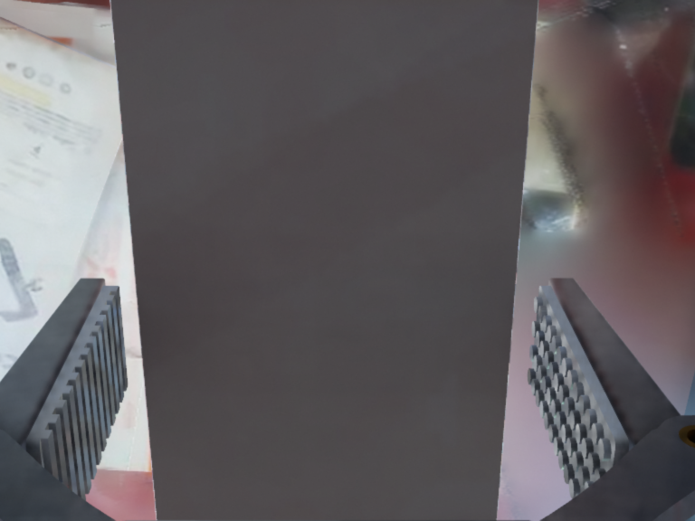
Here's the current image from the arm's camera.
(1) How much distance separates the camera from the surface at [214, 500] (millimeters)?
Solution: It's about 204 mm away.
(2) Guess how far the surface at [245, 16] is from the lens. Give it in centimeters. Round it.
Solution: It's about 17 cm away.
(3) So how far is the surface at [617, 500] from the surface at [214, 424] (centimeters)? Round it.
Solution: Close to 10 cm.
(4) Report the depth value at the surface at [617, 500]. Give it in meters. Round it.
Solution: I'd estimate 0.12 m.
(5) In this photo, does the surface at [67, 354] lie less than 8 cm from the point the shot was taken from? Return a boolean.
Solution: false
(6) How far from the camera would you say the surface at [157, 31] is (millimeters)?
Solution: I'd say 167 mm.
